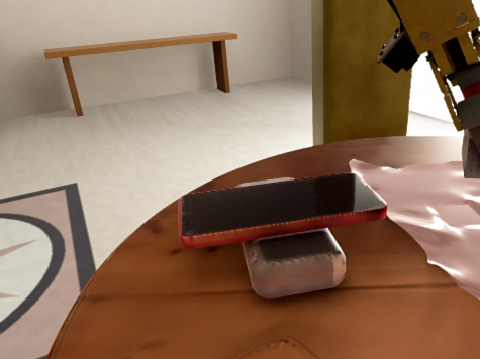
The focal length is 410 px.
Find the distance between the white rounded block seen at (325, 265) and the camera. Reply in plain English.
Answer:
The white rounded block seen at (325, 265) appears at a camera distance of 0.291m.
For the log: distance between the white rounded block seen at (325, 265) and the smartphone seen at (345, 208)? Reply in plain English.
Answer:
From the white rounded block seen at (325, 265) to the smartphone seen at (345, 208) it is 0.059m.
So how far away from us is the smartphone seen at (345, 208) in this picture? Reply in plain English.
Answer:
The smartphone seen at (345, 208) lies at roughly 0.331m from the camera.
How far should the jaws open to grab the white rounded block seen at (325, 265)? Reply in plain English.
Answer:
The estimated width of the white rounded block seen at (325, 265) is 0.046m.
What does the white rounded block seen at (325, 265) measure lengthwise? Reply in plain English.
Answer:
The overall length of the white rounded block seen at (325, 265) works out to 0.070m.
